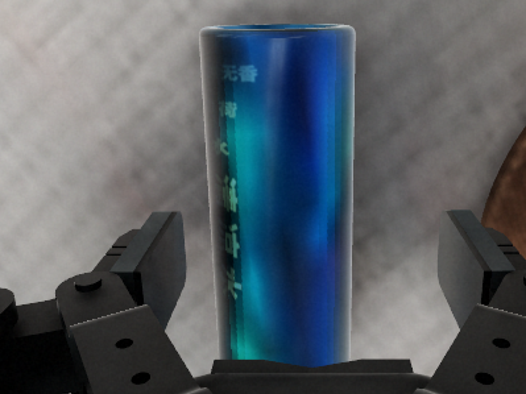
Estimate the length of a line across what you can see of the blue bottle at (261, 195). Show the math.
True span ≈ 3.8 cm
Edges: (208, 195), (352, 195)
Apparent span = 352 - 208 = 144 px
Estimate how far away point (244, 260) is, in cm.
14.2
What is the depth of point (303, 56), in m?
0.127
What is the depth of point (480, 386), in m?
0.072
